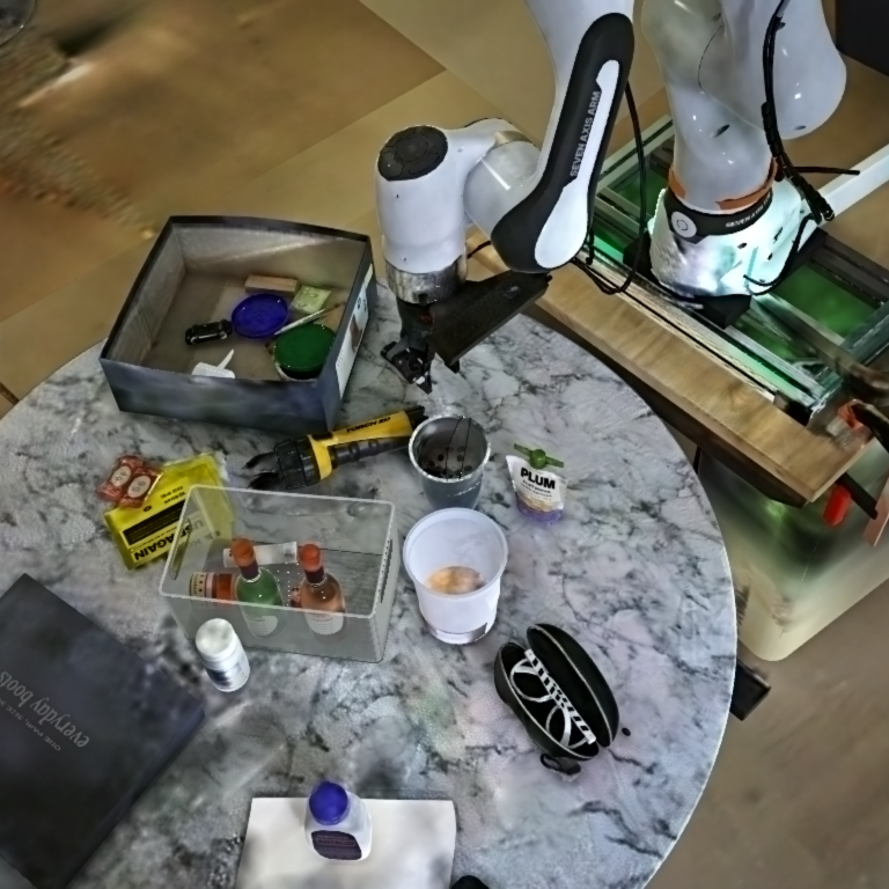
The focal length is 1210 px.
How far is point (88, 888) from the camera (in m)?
1.320
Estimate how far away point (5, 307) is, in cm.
285.4
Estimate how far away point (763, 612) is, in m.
2.016
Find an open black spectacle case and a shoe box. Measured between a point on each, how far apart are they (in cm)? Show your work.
Open black spectacle case: pixel (550, 652), depth ≈ 138.7 cm
Shoe box: pixel (145, 345), depth ≈ 173.8 cm
Difference in the image plane ≈ 64.5 cm
Depth difference = 173.8 − 138.7 = 35.1 cm
Straight-line distance = √(difference in the image plane² + depth difference²) = √(64.5² + 35.1²) = 73.4 cm
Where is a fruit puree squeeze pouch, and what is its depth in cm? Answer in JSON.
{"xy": [530, 486], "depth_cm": 146.4}
